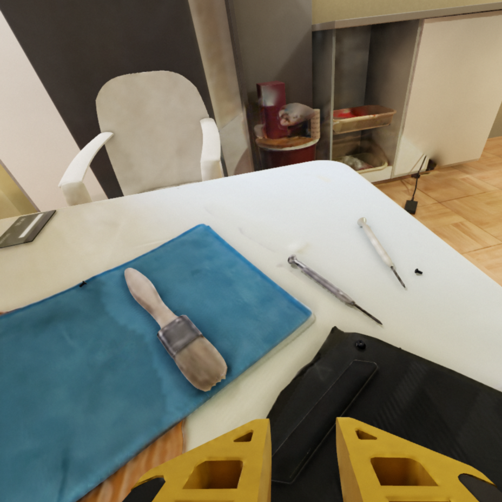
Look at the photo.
Operator: Please check if the fingers are aligned to the wooden paintbrush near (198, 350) within 3 centimeters. Answer yes or no.
Robot: No.
Operator: Find the gripper displacement, left-right and up-down in the camera view, that aligns it with the small silver screwdriver near (367, 229). (in cm) Leave out the unit. Count right and up as positive.
Robot: [8.1, 3.3]
Operator: How much further along its pointing direction must the tool tip go to reach the level of the wooden paintbrush, in cm? Leave out the unit.
Robot: 9.2
Operator: Say whether the silver screwdriver near (291, 259) is less than 9 centimeters from the pincer tips. Answer yes or no.
Robot: No.
Operator: Tell me the horizontal and vertical moves to align the end effector with pixel (189, 240). (in cm) Leave out the unit. Use signs: + is right and up.
Robot: [-11.9, 1.8]
